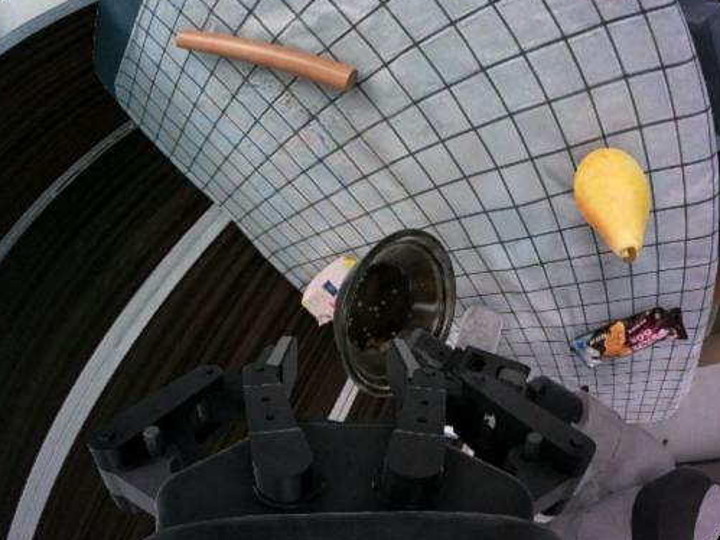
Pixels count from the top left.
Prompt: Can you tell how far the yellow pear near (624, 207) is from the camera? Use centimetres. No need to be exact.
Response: 17 cm

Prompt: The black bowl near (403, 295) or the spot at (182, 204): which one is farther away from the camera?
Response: the spot at (182, 204)

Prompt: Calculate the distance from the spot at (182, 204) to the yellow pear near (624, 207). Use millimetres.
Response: 743 mm

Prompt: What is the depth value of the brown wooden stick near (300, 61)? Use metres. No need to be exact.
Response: 0.25 m

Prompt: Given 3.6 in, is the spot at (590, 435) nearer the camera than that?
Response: no

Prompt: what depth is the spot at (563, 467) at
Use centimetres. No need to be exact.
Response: 6 cm

